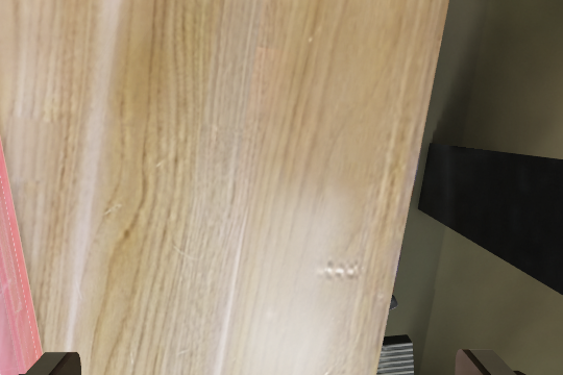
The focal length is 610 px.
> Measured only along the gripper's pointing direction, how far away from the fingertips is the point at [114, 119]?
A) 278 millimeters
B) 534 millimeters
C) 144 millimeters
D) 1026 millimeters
A)
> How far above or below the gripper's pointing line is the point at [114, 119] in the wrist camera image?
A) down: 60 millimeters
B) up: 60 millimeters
B)
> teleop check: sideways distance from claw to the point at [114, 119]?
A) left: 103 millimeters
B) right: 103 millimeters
A)
